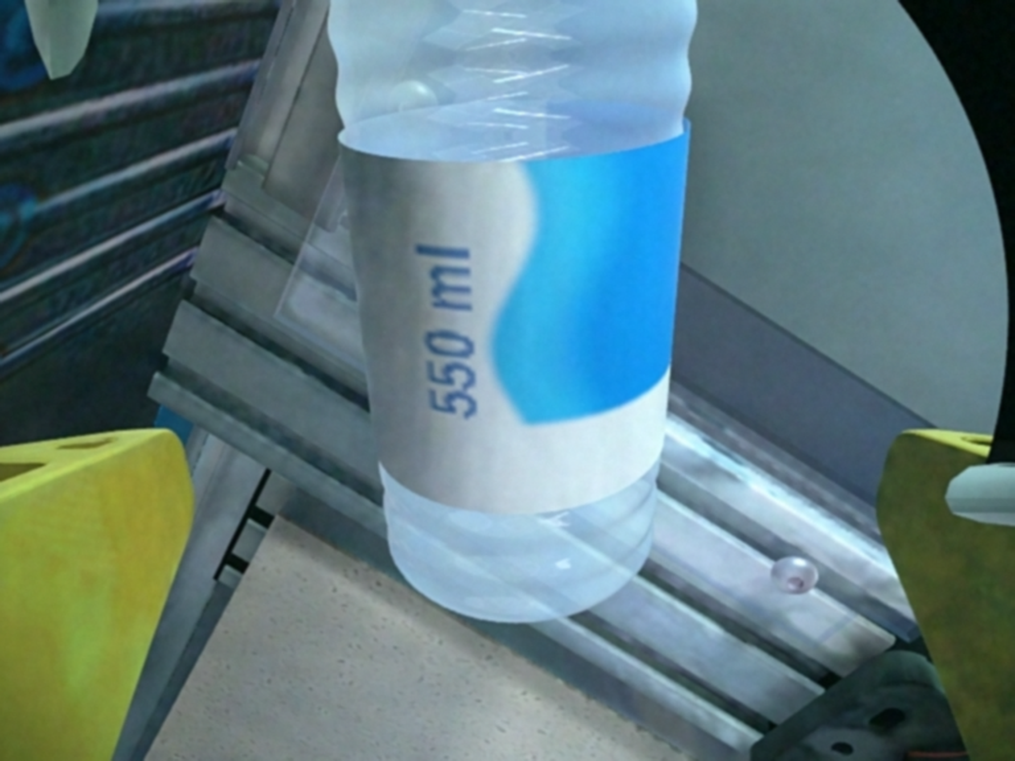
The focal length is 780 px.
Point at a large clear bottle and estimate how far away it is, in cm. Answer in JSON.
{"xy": [568, 338], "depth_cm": 13.2}
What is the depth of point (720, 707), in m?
0.262
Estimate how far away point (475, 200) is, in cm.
12.0
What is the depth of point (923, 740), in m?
0.213
